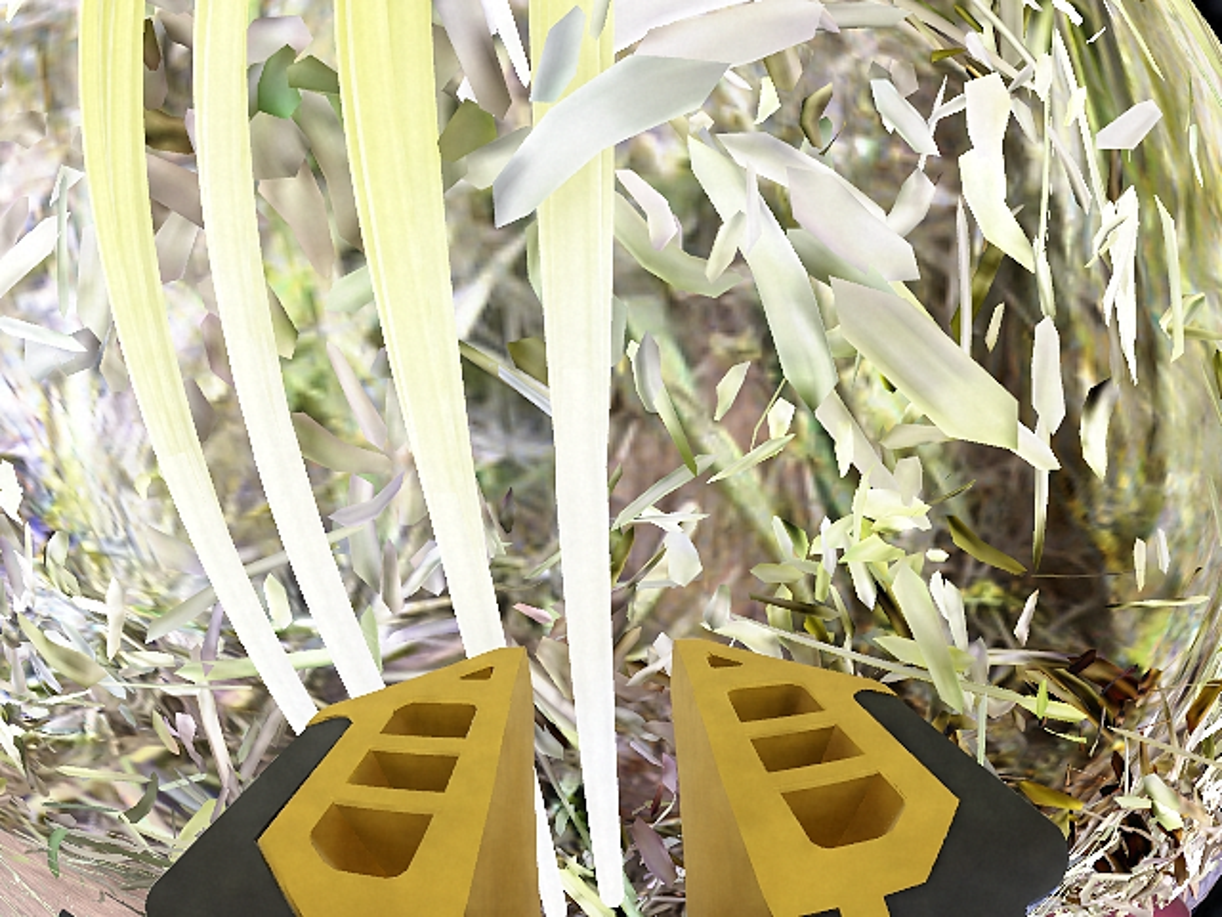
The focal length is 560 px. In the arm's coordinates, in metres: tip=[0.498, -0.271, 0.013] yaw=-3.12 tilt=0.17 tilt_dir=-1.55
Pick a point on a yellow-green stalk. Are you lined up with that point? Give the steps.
Yellow-green stalk: at (386, 186)
Where the gripper would land: (599, 641)
Gap right in the image ≈ -0.026 m
Gap up in the image ≈ 0.076 m
Image right, in the arm's axes = (cos(yaw), sin(yaw)) = (cos(-3.12), sin(-3.12)) = (-1.000, -0.022)
Image up, in the arm's axes = (-sin(yaw), cos(yaw)) = (0.022, -1.000)
Move = gap right × image right + gap up × image up = -0.026 × (-1.000, -0.022) + 0.076 × (0.022, -1.000) = (0.028, -0.075) m
Target = tip + move = (0.498, -0.271) + (0.028, -0.075) = (0.526, -0.346) m
Distance to move = √(0.028² + (-0.075)²) = 0.080 m
Lined up (within 0.02 m)? 0.080 ≥ 0.02, so no
